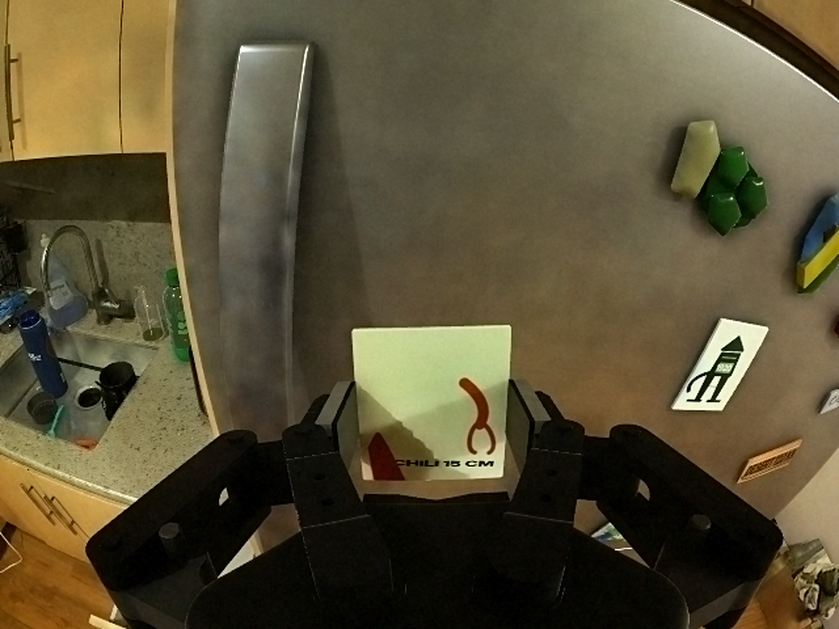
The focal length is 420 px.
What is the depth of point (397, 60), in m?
0.163
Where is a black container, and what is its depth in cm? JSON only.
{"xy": [116, 391], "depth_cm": 86.0}
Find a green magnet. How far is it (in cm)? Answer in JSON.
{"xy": [741, 205], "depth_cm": 18.5}
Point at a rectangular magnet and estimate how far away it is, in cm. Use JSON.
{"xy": [776, 459], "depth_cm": 32.2}
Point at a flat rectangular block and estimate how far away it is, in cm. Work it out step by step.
Pixel: (447, 379)
Opposite edges: (358, 405), (507, 401)
Size in pixels = √((507 − 358)² + (405 − 401)²) = 149 px
Actual size ≈ 5.4 cm
Depth = focal length × actual size ÷ size in pixels = 420 × 5.4 ÷ 149 = 15.2 cm
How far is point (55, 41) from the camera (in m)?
0.448
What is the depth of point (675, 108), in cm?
16.7
